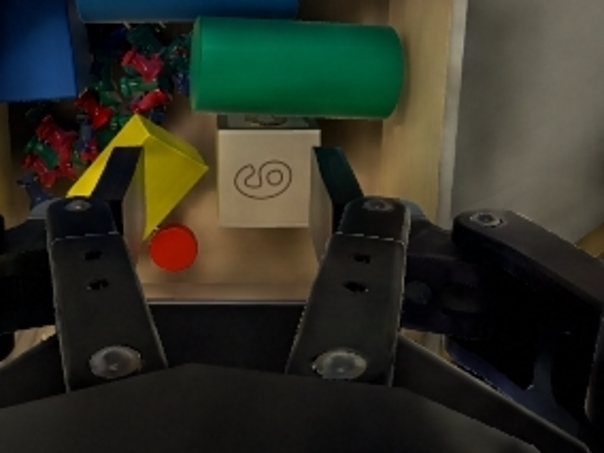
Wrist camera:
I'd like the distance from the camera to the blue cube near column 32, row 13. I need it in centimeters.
Approximately 20.7 cm.
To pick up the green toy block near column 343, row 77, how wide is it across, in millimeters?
About 26 mm across.
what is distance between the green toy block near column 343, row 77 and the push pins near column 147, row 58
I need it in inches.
Best guess: 2.5 in.
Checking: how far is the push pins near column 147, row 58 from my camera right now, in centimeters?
Roughly 23.2 cm.
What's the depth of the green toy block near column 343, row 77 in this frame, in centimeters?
Maybe 20.6 cm.
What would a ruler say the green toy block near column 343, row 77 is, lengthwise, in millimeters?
59 mm or so.
